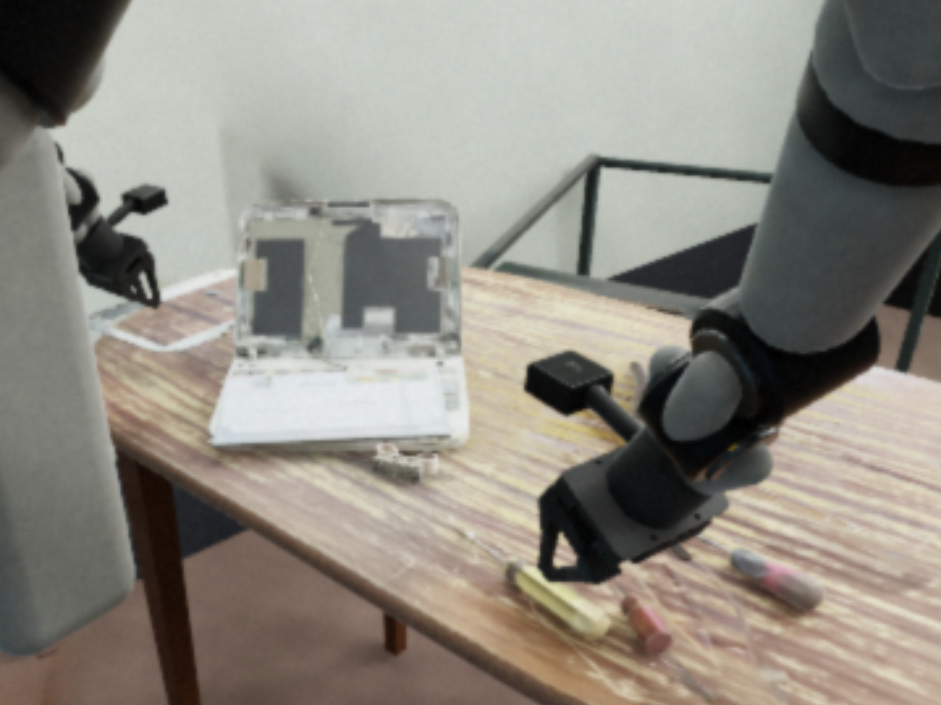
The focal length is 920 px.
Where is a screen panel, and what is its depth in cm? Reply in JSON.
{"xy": [352, 397], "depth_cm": 96.6}
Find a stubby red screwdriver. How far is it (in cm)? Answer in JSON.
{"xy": [659, 643], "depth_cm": 63.7}
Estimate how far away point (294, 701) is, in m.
1.65
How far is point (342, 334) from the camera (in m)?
1.06
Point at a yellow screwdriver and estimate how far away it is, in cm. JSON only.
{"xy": [588, 617], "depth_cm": 64.9}
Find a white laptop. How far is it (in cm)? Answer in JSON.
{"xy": [404, 279], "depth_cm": 106.1}
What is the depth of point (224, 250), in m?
1.81
